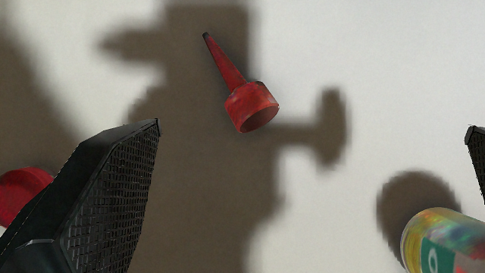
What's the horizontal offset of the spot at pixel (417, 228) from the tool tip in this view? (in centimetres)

right: 7.0

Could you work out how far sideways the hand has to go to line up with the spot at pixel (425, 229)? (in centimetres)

right: 7.1

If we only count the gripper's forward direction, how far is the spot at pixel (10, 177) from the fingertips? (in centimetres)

5.6

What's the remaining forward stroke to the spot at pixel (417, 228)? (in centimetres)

5.1

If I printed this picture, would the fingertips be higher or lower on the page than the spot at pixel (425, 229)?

higher

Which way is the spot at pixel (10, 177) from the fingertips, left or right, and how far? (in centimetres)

left: 14.8

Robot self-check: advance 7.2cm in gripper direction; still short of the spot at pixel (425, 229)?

no

